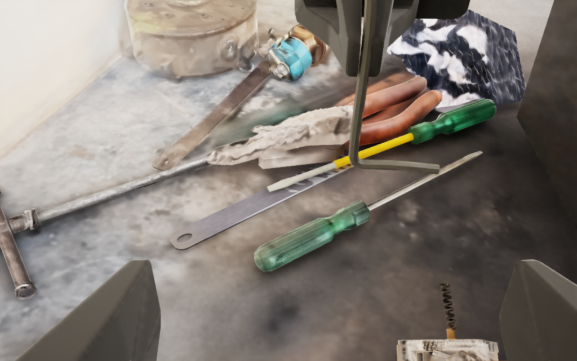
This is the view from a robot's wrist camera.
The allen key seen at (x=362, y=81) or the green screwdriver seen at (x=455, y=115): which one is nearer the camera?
The allen key

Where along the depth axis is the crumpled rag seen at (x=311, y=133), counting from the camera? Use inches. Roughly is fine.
19 in

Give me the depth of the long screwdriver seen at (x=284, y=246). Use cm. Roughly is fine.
40 cm

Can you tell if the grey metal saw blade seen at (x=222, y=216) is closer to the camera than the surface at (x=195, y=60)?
Yes

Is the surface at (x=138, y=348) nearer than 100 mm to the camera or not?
Yes

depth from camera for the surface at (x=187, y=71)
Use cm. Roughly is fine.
61 cm

